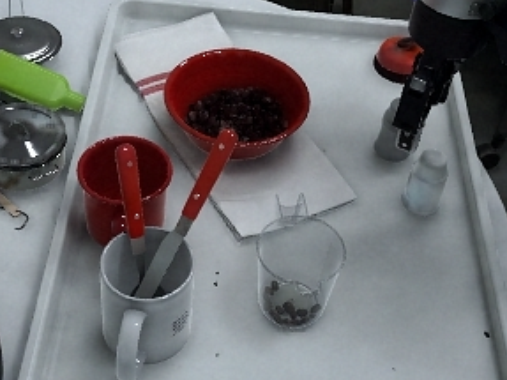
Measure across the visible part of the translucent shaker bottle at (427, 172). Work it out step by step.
Real size: about 7.9 cm
Edges: (416, 215), (434, 148)
Size in pixels = sqrt((434 - 416)^2 + (215 - 148)^2) = 69 px
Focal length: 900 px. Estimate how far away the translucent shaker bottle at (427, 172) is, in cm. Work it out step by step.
Distance from the camera = focal length * real size / size in pixels = 900 * 7.9 / 69 = 103.0 cm
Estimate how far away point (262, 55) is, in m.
1.06
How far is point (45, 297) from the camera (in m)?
0.82
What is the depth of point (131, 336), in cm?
73.9
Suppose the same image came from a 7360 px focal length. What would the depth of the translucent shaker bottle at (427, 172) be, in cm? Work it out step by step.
Distance from the camera = focal length * real size / size in pixels = 7360 * 7.9 / 69 = 842.7 cm
